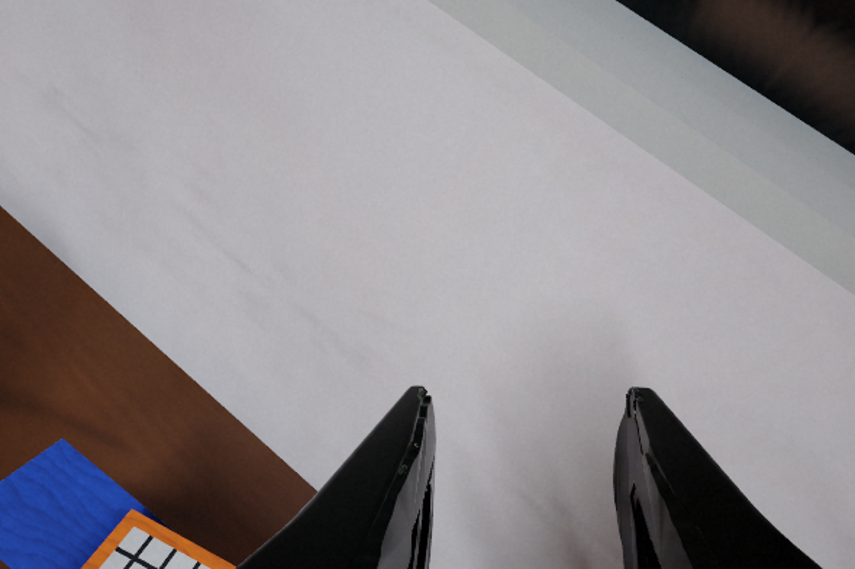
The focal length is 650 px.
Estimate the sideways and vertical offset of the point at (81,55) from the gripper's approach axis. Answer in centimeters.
Left: 26 centimetres, down: 3 centimetres.

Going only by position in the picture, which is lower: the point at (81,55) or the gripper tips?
The gripper tips.

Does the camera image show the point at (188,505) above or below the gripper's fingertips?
Below.

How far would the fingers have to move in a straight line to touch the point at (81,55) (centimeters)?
42 centimetres.

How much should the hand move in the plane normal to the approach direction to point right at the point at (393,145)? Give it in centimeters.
Left: 6 centimetres, down: 5 centimetres.

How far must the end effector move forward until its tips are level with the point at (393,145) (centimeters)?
22 centimetres.

